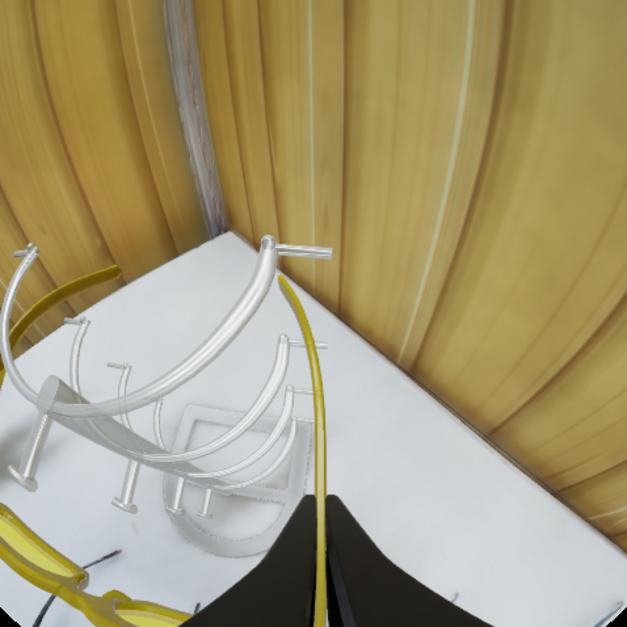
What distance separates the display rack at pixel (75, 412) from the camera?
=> 6.2 cm
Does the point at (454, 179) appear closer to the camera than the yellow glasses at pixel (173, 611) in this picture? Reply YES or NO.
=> NO
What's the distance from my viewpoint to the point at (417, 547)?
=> 20.3 cm
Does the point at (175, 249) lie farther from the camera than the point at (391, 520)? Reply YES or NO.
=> YES
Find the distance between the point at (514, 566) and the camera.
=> 17.1 cm
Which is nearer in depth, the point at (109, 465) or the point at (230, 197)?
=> the point at (109, 465)
